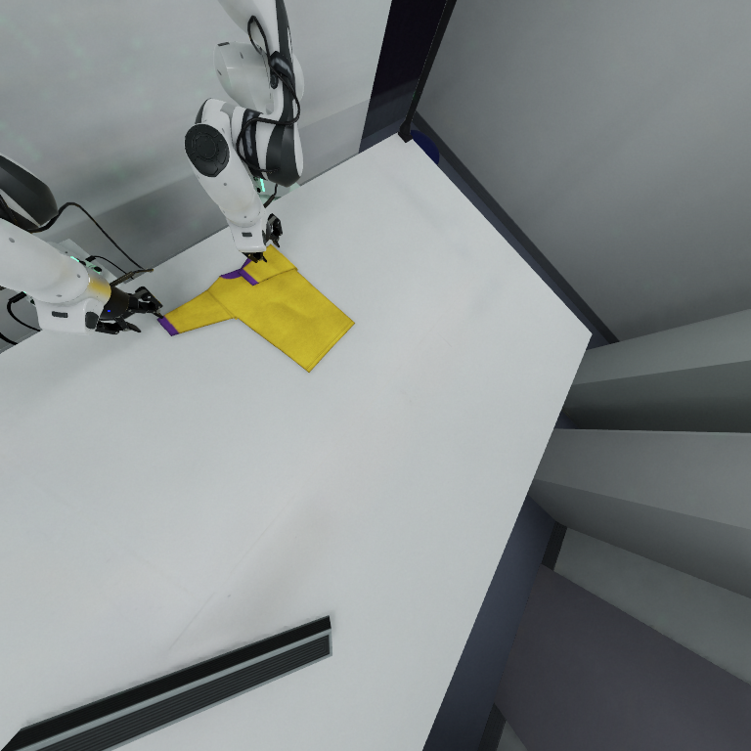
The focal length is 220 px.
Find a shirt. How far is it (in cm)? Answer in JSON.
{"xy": [307, 339], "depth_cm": 79.5}
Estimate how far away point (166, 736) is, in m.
0.52
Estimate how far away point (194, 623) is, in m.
0.57
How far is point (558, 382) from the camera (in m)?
1.18
